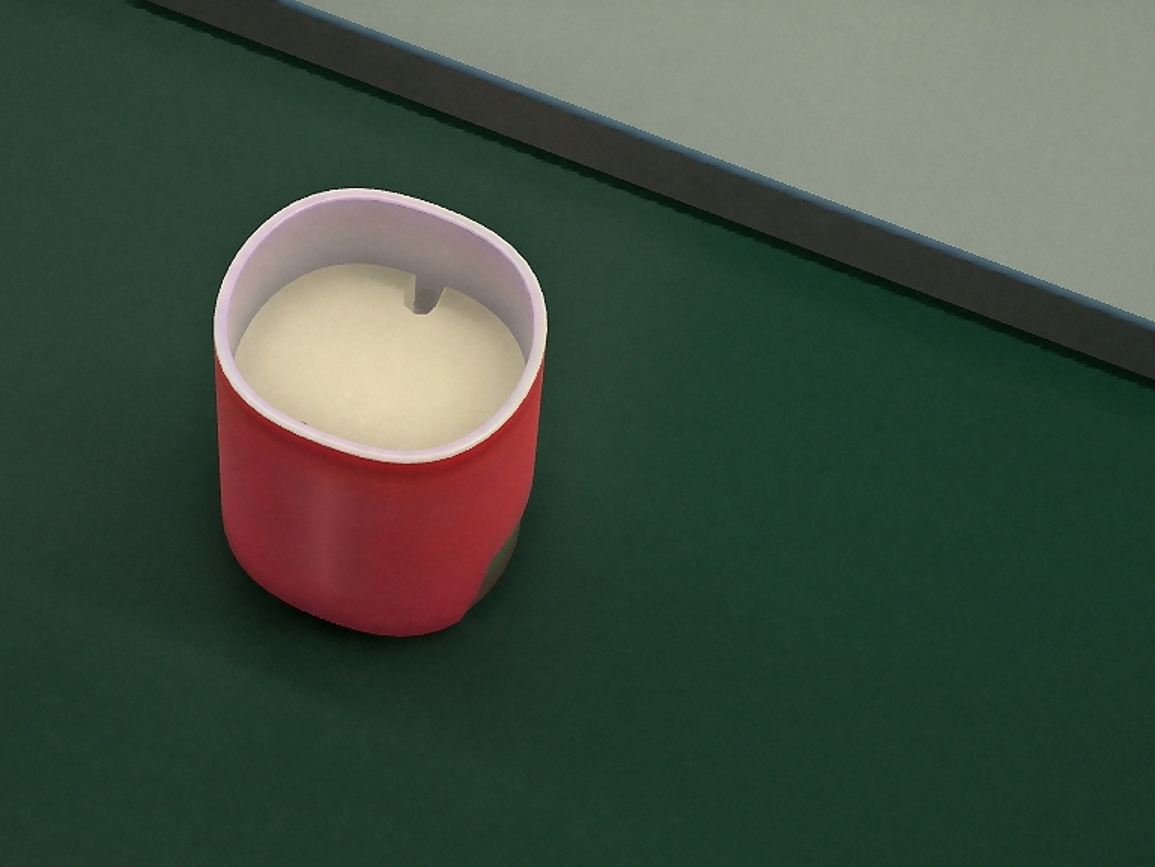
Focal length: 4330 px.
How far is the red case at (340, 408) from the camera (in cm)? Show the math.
True span ≈ 3.0 cm
Endpoints: (216, 397), (538, 427)
Span in the image = √((538 − 216)² + (427 − 397)²) = 323 px
Depth = focal length × true span / span in the image = 4330 × 3.0 / 323 = 40.2 cm
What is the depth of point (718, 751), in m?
0.413
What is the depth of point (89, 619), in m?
0.419
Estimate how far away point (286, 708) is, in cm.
41.5
